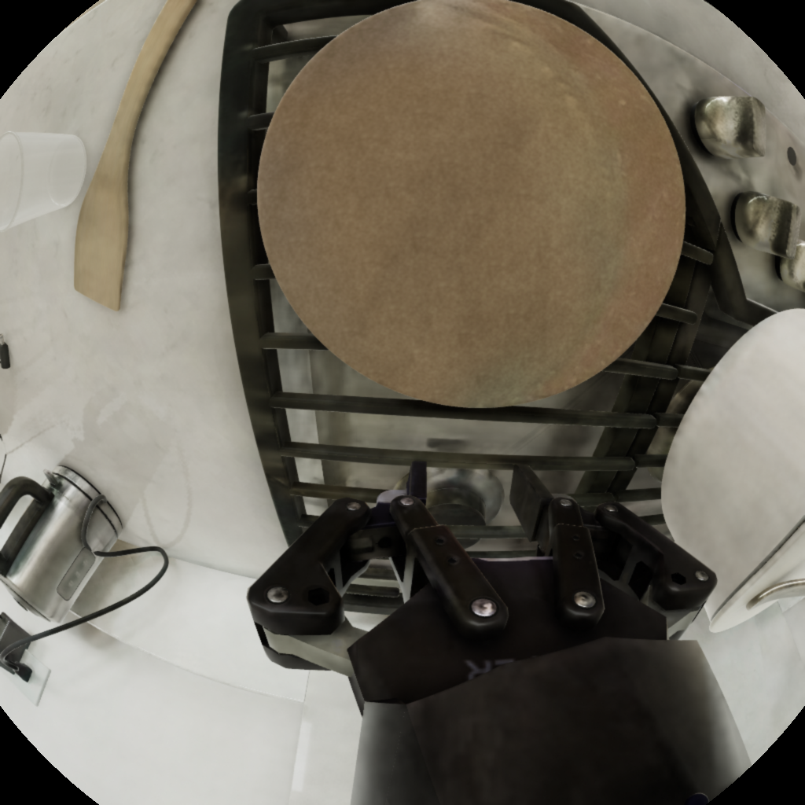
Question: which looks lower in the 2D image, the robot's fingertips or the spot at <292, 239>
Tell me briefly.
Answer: In the 2D image, the robot's fingertips appear lower than the spot at <292, 239>.

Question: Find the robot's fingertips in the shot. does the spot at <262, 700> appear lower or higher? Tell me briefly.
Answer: In the shot, the spot at <262, 700> appears lower than the robot's fingertips.

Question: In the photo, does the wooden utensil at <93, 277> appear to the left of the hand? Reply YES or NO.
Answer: YES

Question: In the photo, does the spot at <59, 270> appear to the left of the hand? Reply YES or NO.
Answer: YES

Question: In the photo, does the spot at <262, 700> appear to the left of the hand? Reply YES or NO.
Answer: YES

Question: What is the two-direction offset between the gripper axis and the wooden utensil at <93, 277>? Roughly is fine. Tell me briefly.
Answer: Move 27cm to the left and 13cm up.

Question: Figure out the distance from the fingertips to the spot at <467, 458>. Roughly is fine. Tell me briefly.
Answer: I estimate 3cm.

